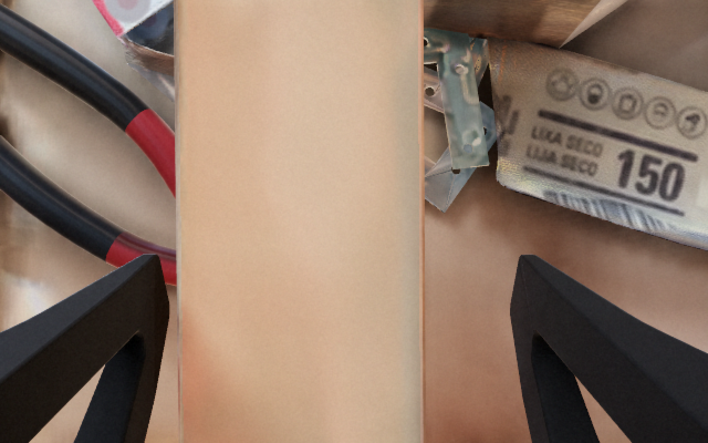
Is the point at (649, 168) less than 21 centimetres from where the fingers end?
Yes
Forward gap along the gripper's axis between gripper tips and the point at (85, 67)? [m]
0.112 metres
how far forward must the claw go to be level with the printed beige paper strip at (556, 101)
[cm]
11.8 centimetres
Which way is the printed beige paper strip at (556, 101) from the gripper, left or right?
Right
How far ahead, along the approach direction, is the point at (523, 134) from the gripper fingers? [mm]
111 millimetres
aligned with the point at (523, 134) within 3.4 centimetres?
No
